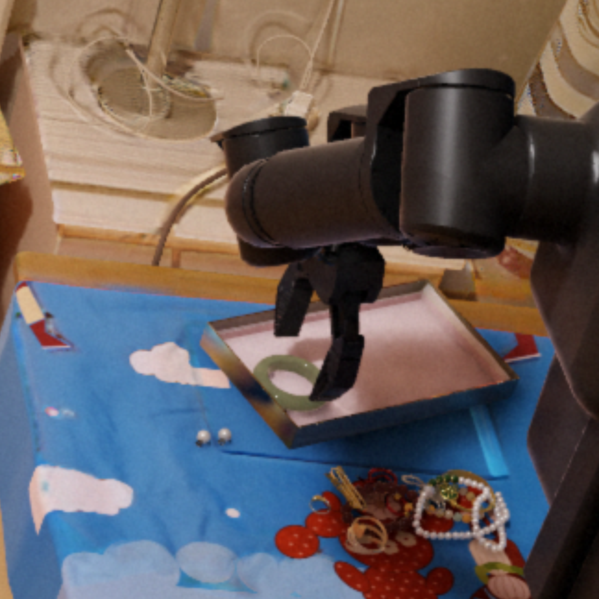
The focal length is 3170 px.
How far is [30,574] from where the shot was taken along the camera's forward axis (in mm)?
3069

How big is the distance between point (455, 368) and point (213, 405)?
30.6 cm

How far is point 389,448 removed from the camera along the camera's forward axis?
10.708ft

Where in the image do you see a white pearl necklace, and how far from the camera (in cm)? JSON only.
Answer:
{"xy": [446, 492], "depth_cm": 320.3}

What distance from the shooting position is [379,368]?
3365mm

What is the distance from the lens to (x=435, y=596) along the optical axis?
3099 mm

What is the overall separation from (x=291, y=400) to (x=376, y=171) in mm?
729

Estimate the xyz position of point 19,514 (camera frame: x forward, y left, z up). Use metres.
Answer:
(3.126, 0.277, -0.213)

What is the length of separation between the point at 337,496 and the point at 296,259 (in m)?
0.469

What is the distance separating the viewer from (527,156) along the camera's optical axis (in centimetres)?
251.3

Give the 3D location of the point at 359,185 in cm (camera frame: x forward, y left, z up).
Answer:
(256.5, -4.8, 9.2)

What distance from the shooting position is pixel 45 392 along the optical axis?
3179mm

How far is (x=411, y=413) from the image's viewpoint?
329.9 cm

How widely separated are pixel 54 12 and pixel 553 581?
1.600m

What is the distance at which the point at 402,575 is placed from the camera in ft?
10.200

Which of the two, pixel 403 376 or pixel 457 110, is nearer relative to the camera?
pixel 457 110
